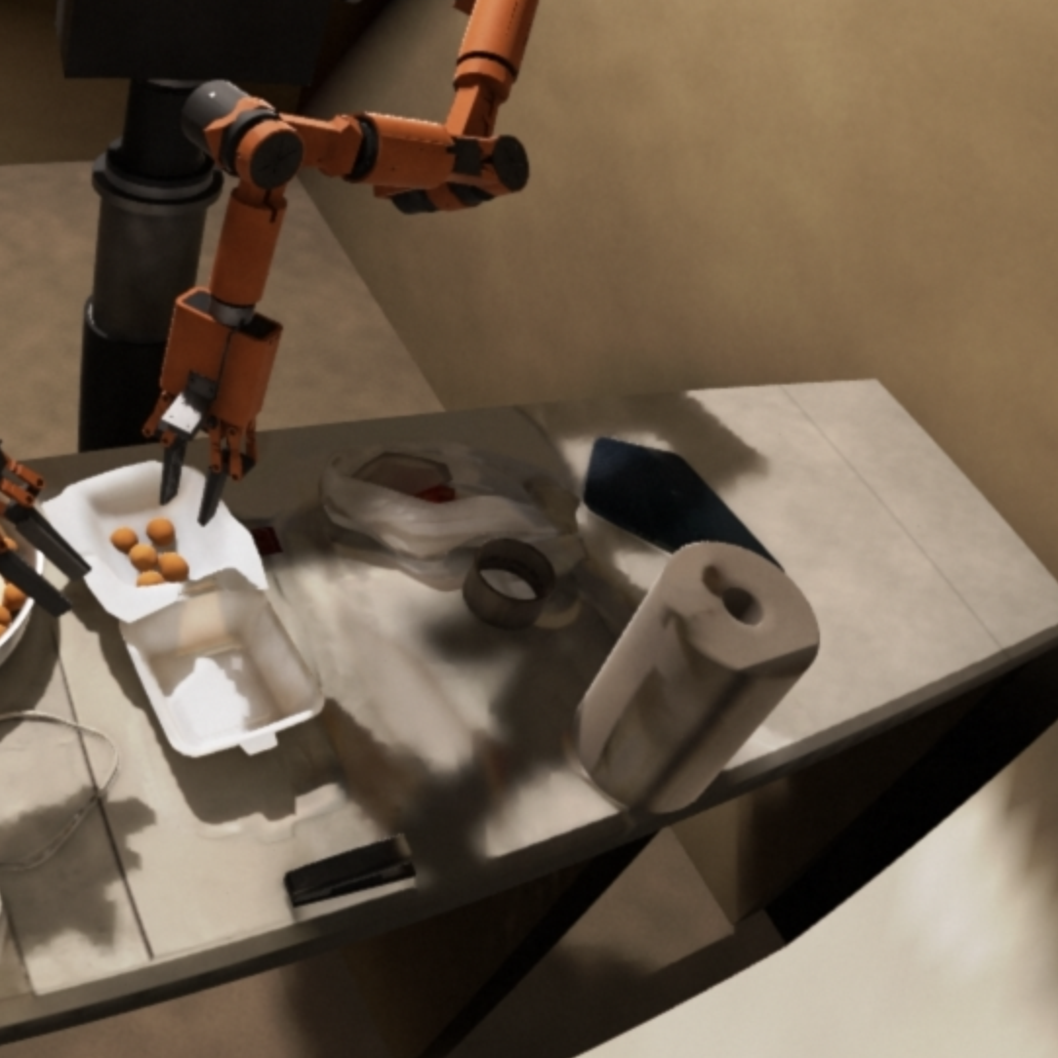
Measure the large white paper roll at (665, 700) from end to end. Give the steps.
Physical span ≈ 25.3 cm
Endpoints: (596, 784), (776, 568)
Span in the image = √((776 - 596)² + (784 - 568)²) = 281 px
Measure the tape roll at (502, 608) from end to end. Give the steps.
Physical span ≈ 9.7 cm
Endpoints: (487, 624), (528, 542)
Span in the image = √((528 - 487)² + (624 - 542)²) = 92 px
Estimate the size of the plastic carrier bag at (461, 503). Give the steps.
Physical span ≈ 27.0 cm
Endpoints: (318, 486), (575, 518)
Span in the image = √((575 - 318)² + (518 - 486)²) = 259 px
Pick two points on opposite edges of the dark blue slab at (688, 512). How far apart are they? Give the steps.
Physical span ≈ 25.6 cm
Endpoints: (589, 460), (774, 557)
Span in the image = √((774 - 589)² + (557 - 460)²) = 209 px
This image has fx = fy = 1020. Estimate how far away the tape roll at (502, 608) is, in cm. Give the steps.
Distance from the camera = focal length × physical span / span in the image = 1020 × 9.7 / 92 = 107.5 cm
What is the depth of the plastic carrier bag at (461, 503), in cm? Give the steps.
Distance from the camera = focal length × physical span / span in the image = 1020 × 27.0 / 259 = 106.3 cm
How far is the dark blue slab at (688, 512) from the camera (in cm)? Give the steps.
Distance from the camera = focal length × physical span / span in the image = 1020 × 25.6 / 209 = 124.9 cm
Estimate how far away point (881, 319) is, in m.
1.652
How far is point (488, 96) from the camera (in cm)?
97.9
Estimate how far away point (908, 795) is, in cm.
174.2
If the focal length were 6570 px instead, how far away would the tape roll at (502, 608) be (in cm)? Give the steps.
Distance from the camera = focal length × physical span / span in the image = 6570 × 9.7 / 92 = 692.7 cm
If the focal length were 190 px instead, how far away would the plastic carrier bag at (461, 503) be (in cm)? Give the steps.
Distance from the camera = focal length × physical span / span in the image = 190 × 27.0 / 259 = 19.8 cm
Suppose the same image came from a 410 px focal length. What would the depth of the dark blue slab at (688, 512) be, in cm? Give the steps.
Distance from the camera = focal length × physical span / span in the image = 410 × 25.6 / 209 = 50.2 cm
